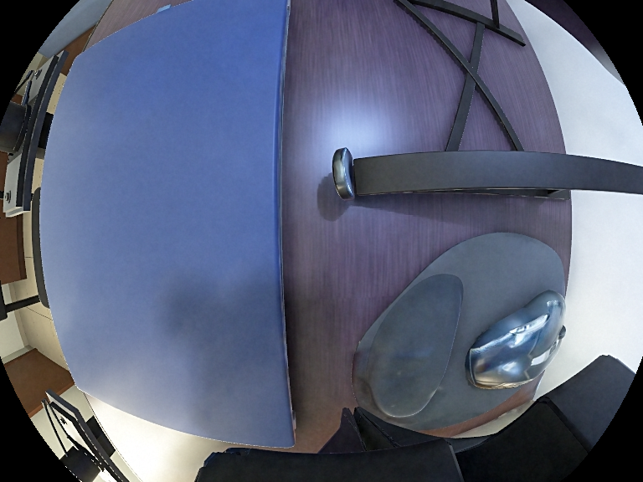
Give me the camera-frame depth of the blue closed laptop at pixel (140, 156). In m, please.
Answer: 0.104 m, roughly.
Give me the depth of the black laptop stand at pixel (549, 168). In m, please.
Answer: 0.079 m, roughly.
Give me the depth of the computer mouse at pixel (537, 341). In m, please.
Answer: 0.107 m, roughly.
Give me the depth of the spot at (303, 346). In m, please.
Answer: 0.136 m, roughly.
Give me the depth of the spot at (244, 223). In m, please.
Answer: 0.110 m, roughly.
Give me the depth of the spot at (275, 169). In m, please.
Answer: 0.110 m, roughly.
